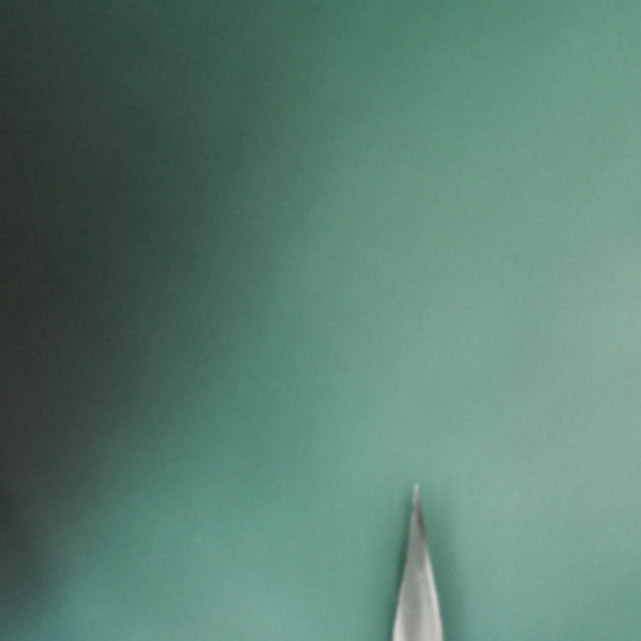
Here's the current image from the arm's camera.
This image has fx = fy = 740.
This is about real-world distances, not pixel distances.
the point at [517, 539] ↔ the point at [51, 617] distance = 10.9 centimeters.
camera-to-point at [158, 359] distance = 17.6 centimeters.
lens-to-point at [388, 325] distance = 17.0 centimeters.
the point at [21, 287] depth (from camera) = 18.1 centimeters.
